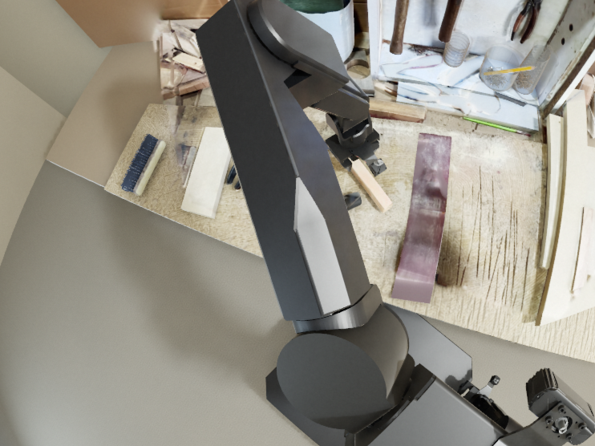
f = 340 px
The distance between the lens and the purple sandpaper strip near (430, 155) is 30 inches.
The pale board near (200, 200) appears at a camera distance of 32 inches.
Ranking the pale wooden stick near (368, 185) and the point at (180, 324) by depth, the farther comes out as the point at (180, 324).
